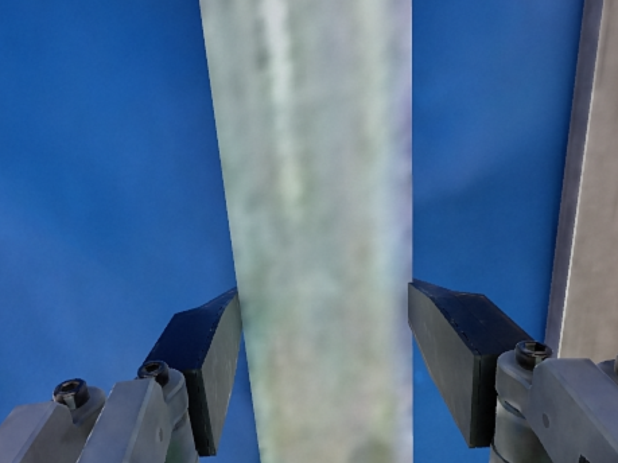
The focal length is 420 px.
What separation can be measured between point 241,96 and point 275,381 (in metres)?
0.085

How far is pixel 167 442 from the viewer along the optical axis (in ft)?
0.200

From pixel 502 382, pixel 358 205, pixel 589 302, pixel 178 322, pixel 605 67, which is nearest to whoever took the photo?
pixel 502 382

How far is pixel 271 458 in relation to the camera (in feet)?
0.445

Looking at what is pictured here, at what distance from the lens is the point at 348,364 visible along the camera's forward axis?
12.7cm

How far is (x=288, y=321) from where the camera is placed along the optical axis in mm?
123

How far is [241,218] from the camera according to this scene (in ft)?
0.379

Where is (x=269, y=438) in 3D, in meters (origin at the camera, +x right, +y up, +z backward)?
(-0.013, -0.069, -0.134)

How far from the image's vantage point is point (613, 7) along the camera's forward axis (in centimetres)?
15.6

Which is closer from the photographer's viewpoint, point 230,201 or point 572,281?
point 230,201

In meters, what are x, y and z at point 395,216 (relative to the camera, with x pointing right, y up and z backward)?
(0.023, 0.004, -0.116)

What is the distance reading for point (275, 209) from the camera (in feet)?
0.378

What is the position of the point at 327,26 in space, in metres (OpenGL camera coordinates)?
(0.004, 0.050, -0.105)

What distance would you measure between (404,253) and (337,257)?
0.061 feet

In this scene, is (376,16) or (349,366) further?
(349,366)

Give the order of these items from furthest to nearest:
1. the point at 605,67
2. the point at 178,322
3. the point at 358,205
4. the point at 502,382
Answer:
the point at 605,67, the point at 358,205, the point at 178,322, the point at 502,382

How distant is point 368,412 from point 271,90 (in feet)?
0.330

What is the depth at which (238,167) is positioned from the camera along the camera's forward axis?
0.112 m

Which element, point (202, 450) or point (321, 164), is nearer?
point (202, 450)

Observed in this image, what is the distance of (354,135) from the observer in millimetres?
111

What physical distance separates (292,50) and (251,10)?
0.54 inches

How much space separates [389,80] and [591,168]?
0.107 metres
